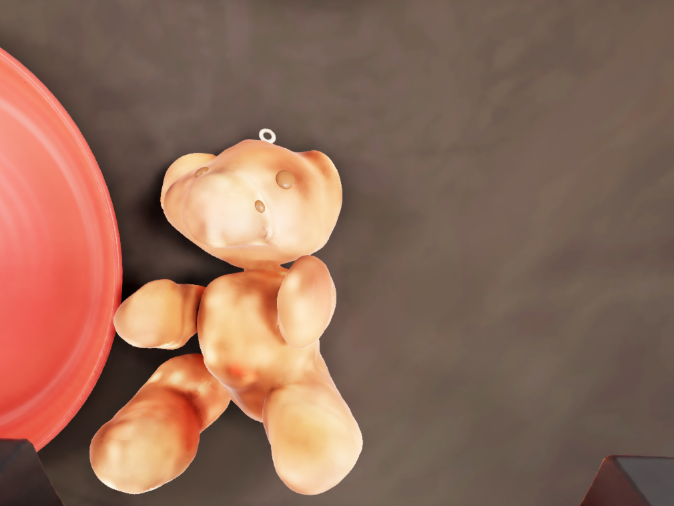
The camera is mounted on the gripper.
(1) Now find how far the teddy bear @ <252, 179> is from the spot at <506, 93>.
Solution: Around 0.106 m.
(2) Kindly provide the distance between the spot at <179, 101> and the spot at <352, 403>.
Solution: Around 0.139 m.
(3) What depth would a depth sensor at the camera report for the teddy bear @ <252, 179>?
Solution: Around 0.159 m.
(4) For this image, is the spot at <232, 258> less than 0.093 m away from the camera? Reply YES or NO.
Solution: NO.
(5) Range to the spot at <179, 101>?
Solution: Around 0.201 m.
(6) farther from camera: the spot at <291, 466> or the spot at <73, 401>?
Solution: The spot at <73, 401>.
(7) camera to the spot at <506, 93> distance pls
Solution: Around 0.201 m.
